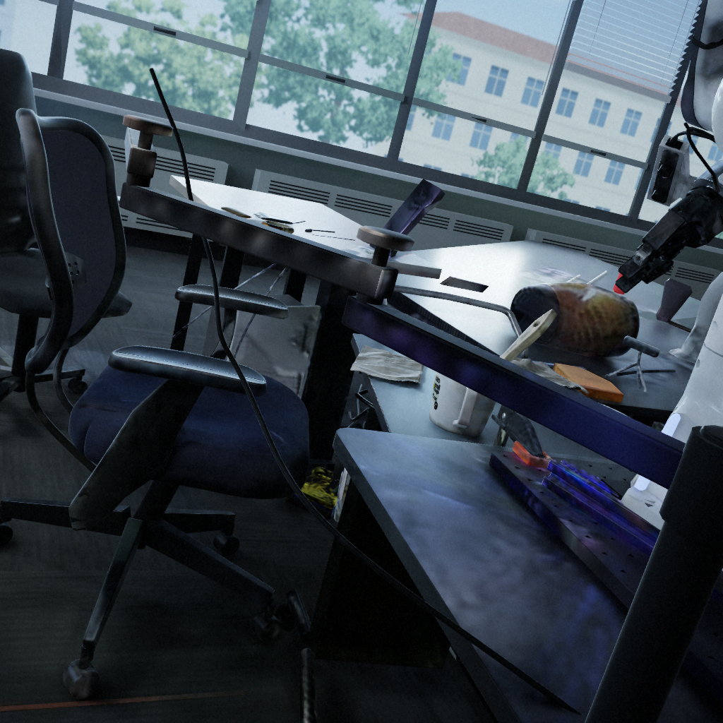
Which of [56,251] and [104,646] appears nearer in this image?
[56,251]

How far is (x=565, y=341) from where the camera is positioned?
101.44 inches

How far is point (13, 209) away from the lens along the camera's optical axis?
7.799ft

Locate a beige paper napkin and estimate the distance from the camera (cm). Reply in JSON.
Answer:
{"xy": [375, 359], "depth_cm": 135.1}

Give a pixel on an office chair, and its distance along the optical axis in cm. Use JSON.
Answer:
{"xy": [112, 423], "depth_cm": 145.7}

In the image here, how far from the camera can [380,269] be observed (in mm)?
531

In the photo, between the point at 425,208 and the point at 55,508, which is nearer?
the point at 55,508

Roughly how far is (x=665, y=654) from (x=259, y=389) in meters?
1.022

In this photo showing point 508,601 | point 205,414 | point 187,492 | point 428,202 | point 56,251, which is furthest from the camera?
point 187,492

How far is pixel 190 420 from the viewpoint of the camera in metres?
1.550

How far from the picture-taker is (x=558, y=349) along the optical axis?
2.612m

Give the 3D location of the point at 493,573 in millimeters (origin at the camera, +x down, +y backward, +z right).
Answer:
(155, -617, 96)

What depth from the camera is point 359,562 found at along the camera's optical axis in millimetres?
1566

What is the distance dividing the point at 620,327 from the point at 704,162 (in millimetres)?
1478

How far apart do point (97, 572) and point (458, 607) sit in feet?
4.773

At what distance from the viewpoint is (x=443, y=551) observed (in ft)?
2.066

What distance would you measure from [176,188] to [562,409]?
229.6 cm

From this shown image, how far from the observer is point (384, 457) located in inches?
30.62

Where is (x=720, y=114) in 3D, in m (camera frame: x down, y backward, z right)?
(-0.182, -0.622, 0.265)
